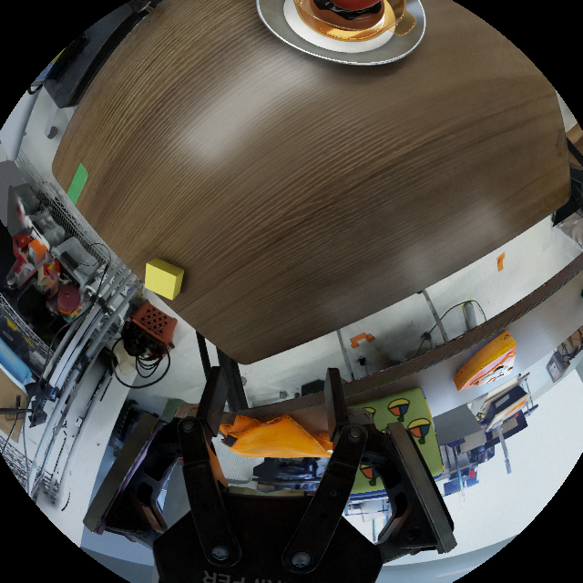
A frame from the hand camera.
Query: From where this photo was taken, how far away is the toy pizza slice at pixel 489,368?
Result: approx. 12 centimetres
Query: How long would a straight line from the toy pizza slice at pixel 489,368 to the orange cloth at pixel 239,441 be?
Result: approx. 24 centimetres
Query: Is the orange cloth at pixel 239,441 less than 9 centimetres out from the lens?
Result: no
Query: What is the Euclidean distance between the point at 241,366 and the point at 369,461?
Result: approx. 165 centimetres
